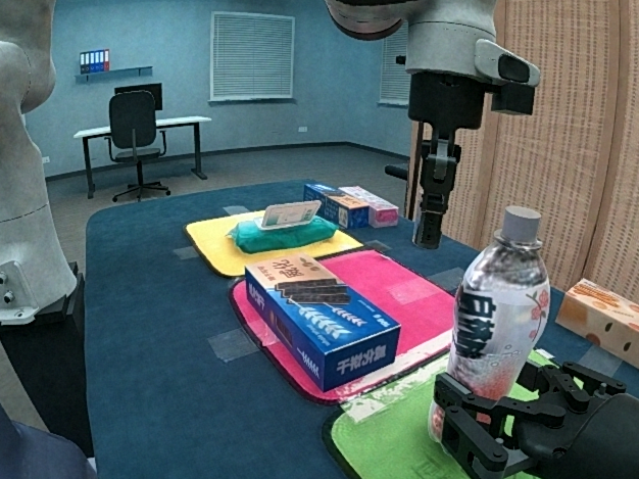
Tell me how far into the scene the teal wet wipes pack located at column 291, row 217 sits, measured from the camera.
[A] 37.5 centimeters [B] 65.2 centimeters
Answer: B
Tell me how far into the scene the small blue cookie box located at column 349, row 218 sits, measured from the camera.
[A] 76.2 centimeters [B] 155.7 centimeters
Answer: A
Tell me how far into the scene the pink cloth located at column 415, row 309 sits, measured from the camera.
[A] 29.9 centimeters [B] 49.1 centimeters
Answer: B
